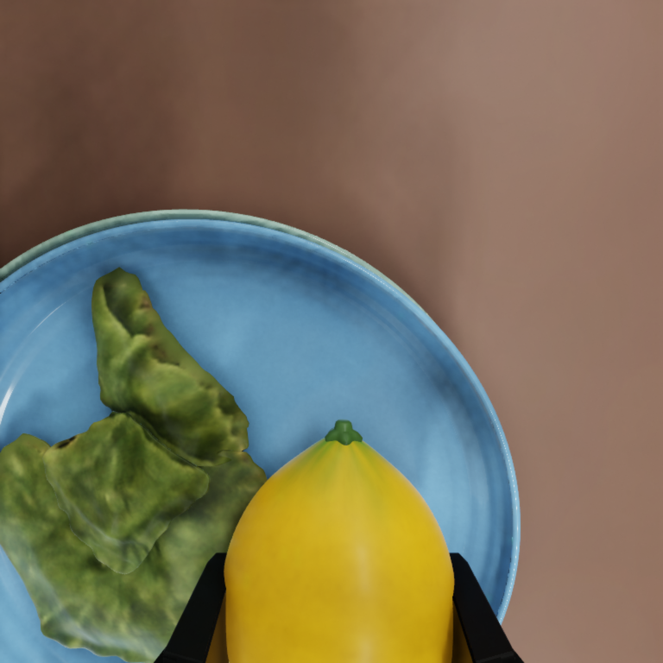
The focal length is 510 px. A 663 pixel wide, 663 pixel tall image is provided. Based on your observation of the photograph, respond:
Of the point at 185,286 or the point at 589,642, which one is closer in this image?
the point at 185,286

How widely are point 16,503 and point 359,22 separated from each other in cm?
20.1

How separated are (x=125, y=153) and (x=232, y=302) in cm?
6.8

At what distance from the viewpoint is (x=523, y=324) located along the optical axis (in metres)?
0.196

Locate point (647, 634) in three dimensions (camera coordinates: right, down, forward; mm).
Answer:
(143, 137, 228)

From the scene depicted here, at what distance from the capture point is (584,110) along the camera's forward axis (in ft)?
0.585

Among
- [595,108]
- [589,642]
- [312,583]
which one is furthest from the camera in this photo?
[589,642]

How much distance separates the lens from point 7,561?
188 millimetres

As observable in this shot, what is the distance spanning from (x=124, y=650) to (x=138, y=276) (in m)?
0.142

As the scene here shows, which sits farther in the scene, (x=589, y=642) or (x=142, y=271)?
(x=589, y=642)

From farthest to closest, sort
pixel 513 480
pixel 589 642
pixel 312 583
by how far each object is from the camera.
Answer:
pixel 589 642 > pixel 513 480 > pixel 312 583

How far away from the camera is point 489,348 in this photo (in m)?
0.198

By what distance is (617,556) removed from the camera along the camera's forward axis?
21.9cm

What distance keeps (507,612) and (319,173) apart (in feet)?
0.672

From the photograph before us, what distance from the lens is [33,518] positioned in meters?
0.169

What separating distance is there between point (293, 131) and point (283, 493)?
12.3cm

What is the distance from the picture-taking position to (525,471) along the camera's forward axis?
8.26 inches

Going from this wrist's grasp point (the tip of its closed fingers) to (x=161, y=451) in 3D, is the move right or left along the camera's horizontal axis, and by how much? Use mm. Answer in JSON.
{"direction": "left", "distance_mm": 52}

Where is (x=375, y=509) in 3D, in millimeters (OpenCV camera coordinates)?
(11, 44, 126)

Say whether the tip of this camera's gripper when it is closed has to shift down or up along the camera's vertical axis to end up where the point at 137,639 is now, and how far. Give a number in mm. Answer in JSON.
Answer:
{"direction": "down", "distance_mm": 35}

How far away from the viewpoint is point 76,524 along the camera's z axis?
16.1 cm

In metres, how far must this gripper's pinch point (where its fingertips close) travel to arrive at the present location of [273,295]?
0.090

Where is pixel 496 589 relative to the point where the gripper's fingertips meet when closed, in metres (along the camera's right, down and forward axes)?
(0.053, 0.010, 0.011)

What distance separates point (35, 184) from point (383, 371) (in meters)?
0.143

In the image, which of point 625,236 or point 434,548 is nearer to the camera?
point 434,548

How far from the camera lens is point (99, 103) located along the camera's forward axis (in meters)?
0.177

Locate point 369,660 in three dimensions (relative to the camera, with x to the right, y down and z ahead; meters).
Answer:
(0.009, 0.075, 0.115)
